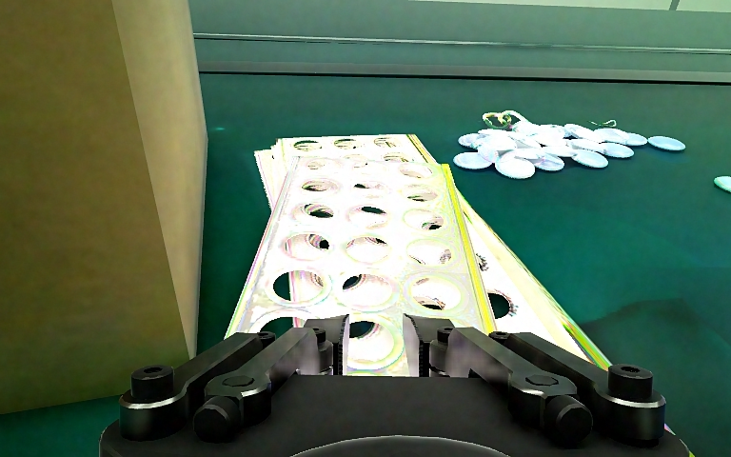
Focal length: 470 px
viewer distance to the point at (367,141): 41.3cm.
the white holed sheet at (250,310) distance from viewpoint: 21.9cm.
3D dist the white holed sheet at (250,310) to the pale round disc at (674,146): 42.6cm.
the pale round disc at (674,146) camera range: 44.4cm.
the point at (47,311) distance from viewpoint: 16.3cm.
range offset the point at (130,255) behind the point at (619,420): 8.7cm.
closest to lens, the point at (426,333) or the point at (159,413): The point at (159,413).
